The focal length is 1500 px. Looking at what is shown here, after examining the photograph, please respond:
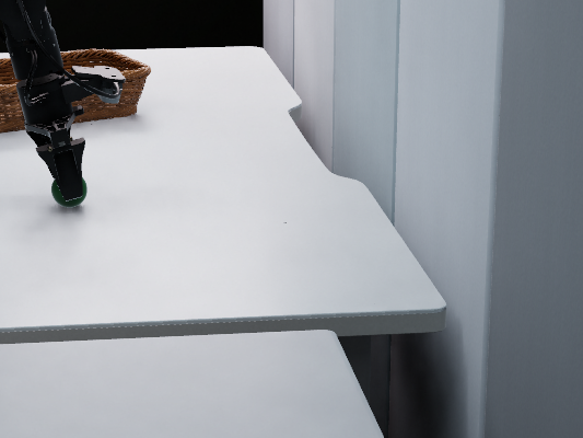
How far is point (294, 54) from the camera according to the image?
2.506m

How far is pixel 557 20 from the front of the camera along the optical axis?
1.151m

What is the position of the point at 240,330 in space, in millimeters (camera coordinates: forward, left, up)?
(1439, 49, -107)

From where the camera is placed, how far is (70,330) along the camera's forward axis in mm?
1414

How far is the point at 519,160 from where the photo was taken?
126.3cm

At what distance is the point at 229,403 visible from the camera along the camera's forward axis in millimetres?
1247

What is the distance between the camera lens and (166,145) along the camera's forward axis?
2055 mm

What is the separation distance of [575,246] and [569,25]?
16.4cm

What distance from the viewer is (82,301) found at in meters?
1.473

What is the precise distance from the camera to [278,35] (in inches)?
106.16

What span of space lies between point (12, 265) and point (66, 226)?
14.2cm

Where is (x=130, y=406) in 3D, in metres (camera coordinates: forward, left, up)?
(1.239, 0.133, -0.156)

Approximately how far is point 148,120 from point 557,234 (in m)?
1.109

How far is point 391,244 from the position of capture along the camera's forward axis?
1.648m

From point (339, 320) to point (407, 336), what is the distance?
0.285 m

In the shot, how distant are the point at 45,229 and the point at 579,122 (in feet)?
2.512

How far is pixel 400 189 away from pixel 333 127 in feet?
1.494

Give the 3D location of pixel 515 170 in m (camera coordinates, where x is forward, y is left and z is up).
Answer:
(1.273, -0.189, 0.041)
